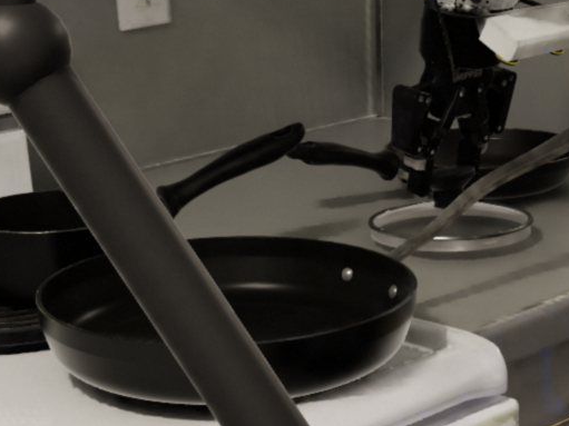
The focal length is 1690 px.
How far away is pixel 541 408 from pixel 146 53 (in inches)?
25.73

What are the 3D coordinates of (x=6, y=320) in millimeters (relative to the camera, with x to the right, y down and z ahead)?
(-216, 84, 1311)

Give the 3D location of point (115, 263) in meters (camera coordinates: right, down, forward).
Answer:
(-0.058, 0.017, 0.579)

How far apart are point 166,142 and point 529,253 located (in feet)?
1.737

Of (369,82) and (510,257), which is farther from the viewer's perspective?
(369,82)

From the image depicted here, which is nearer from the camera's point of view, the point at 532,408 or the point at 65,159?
the point at 65,159

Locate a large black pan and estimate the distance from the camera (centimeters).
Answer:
(324,343), 109.5 centimeters

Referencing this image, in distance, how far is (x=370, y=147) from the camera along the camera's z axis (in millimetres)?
1944

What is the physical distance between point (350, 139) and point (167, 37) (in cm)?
27.2

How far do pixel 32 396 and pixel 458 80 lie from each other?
506 millimetres

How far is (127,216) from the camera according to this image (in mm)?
571

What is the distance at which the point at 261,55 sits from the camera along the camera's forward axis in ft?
6.414

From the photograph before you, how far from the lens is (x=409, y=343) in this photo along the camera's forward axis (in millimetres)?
1263

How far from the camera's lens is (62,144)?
1.869 ft

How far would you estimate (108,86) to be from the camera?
179.8 cm

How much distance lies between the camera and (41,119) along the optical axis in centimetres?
57.0

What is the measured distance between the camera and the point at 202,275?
57.9 cm

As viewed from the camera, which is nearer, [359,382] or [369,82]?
[359,382]
